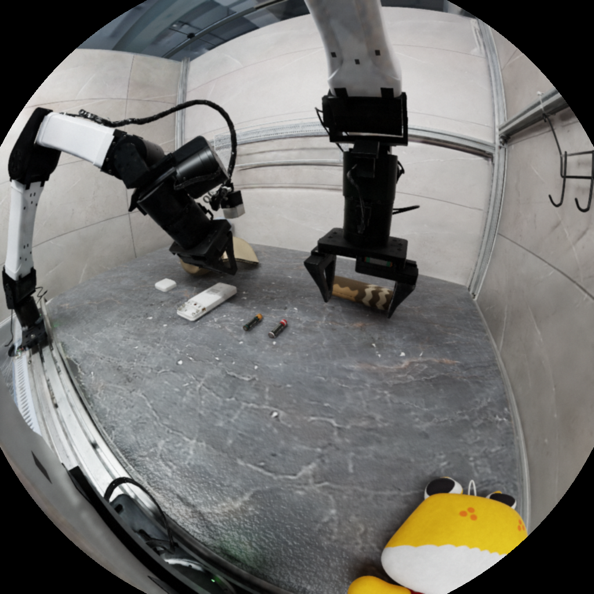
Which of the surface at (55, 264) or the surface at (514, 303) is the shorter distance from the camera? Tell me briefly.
The surface at (514, 303), it seems.
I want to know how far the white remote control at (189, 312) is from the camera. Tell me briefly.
15.6 inches from the camera.
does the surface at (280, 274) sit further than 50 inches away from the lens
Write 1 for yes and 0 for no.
0
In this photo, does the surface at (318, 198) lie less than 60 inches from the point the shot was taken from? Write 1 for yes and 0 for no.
1
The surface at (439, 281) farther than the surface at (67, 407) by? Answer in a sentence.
The gap is 15.4 inches.
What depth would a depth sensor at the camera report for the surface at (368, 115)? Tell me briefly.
6.2 inches or so.
